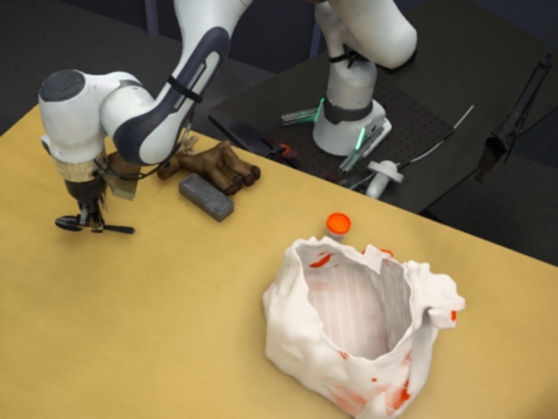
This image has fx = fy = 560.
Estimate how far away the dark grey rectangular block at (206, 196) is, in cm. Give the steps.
Physical size ≈ 13.0 cm
Edges: (183, 179), (229, 214)
Size in the image = √((229 - 183)² + (214 - 179)²) = 58 px
Distance from the camera = focal length × physical size / size in the image = 560 × 13.0 / 58 = 125.5 cm
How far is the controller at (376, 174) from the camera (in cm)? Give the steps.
Physical size ≈ 6.8 cm
Edges: (369, 164), (385, 187)
Size in the image = √((385 - 369)² + (187 - 164)²) = 28 px
Distance from the camera = focal length × physical size / size in the image = 560 × 6.8 / 28 = 136.0 cm
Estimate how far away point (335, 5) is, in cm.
109.4
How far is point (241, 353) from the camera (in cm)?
100.5
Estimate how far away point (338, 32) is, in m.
1.216
